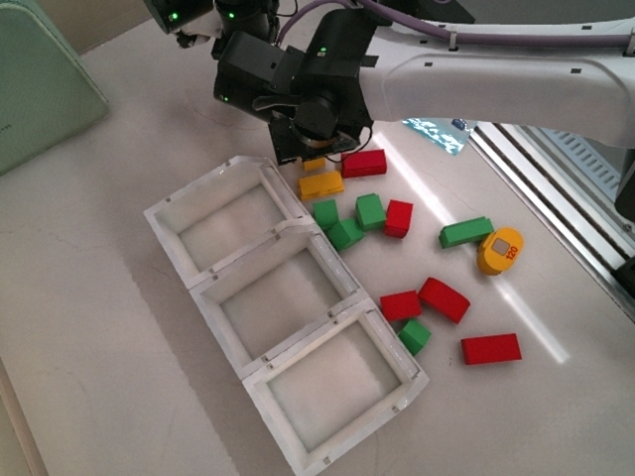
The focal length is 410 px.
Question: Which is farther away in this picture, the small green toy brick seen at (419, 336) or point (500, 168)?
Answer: point (500, 168)

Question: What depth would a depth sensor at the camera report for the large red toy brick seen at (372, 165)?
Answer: around 591 mm

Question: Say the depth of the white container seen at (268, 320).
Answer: around 549 mm

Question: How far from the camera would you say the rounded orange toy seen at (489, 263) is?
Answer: around 532 mm

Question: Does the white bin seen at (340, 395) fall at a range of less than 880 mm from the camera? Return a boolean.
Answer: true

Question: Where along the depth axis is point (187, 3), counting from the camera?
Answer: around 416 mm

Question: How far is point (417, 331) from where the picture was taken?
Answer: around 517 mm

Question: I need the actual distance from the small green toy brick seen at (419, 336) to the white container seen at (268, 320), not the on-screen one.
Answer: around 196 mm

